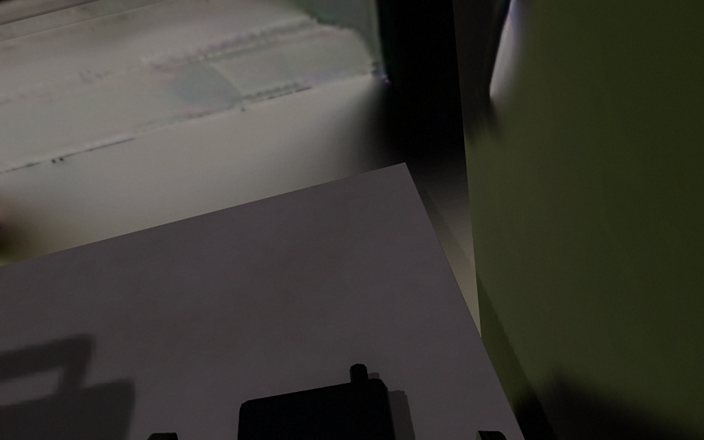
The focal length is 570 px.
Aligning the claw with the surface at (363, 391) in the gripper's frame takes 8 mm right and 14 mm down.
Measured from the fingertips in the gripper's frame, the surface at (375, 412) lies 13 mm right, 19 mm down and 68 mm forward.
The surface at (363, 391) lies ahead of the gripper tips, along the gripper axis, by 77 mm.
